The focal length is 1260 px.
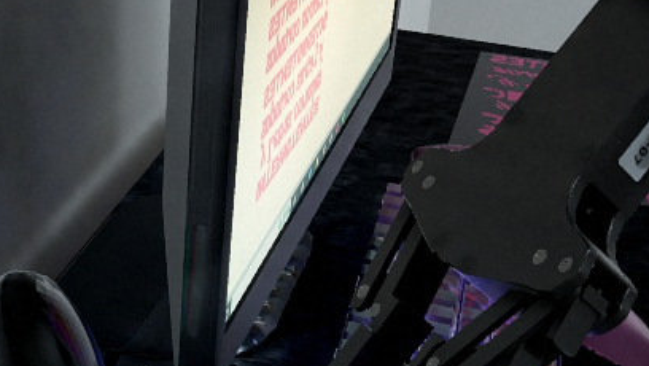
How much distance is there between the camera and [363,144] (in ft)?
3.37

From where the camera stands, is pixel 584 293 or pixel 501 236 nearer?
pixel 584 293

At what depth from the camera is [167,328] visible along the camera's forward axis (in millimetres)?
747

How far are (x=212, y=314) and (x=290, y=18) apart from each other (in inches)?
5.71

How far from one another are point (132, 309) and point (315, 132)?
15.7 cm

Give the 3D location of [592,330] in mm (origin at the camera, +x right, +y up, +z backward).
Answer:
(70, -38, -324)

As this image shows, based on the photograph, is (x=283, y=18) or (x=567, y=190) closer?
(x=567, y=190)

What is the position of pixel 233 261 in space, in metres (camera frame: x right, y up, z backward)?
(-0.042, -0.036, -0.582)

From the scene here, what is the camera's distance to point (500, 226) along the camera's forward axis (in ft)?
1.12

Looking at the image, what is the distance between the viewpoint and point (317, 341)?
29.99 inches

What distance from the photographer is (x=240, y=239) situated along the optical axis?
58.9 cm

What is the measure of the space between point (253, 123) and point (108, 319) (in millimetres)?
232

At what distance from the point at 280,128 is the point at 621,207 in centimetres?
30.6

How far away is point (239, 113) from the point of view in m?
0.53

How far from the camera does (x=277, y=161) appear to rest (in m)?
0.64

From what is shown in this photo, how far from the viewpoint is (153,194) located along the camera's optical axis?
90.1cm

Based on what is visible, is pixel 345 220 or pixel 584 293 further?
pixel 345 220
